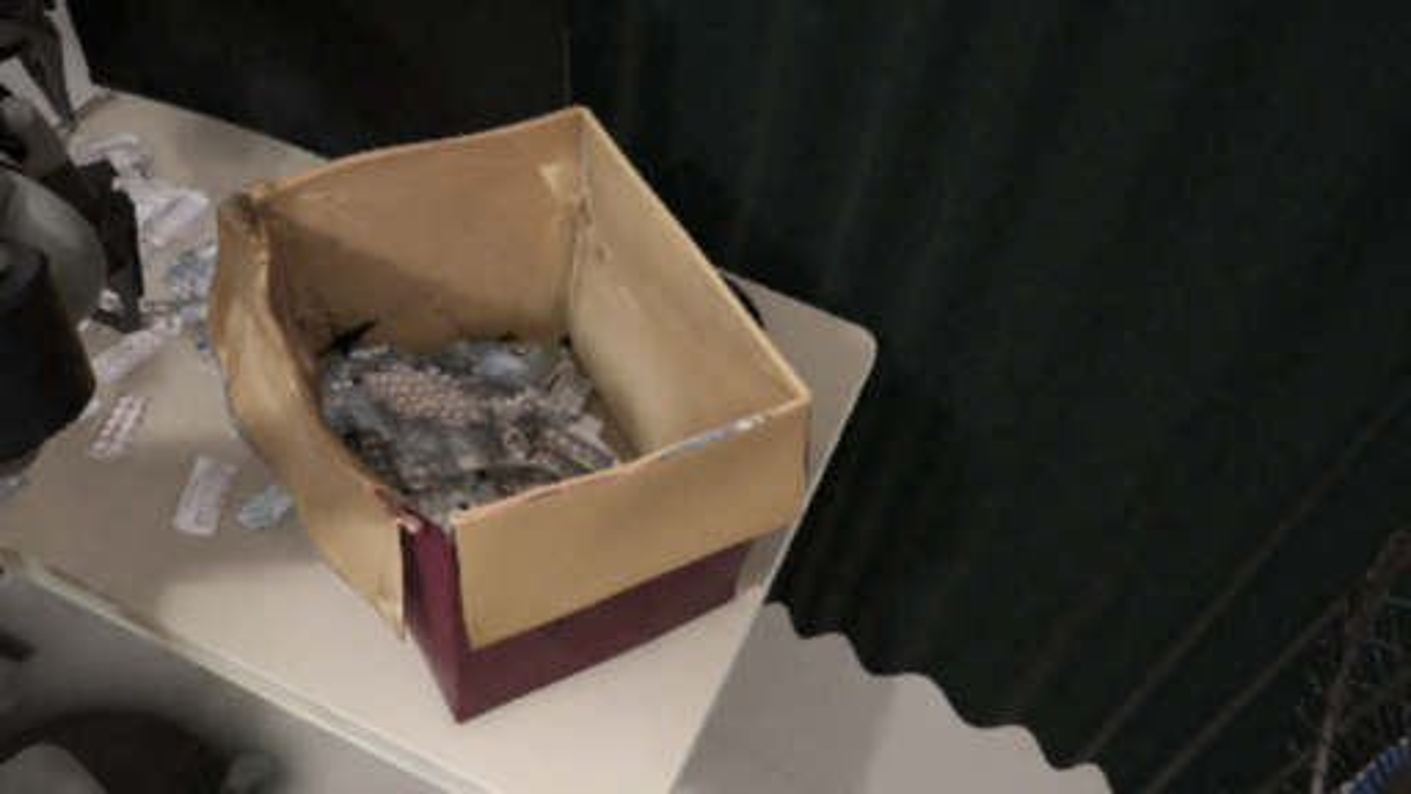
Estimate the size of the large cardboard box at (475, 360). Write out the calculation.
Physical span ≈ 49.7 cm
Endpoints: (322, 164), (683, 625)
Span in pixels = √((683 − 322)² + (625 − 164)²) = 586 px
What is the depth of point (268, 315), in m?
0.912
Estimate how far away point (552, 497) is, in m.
0.833
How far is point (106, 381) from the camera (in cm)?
122.2
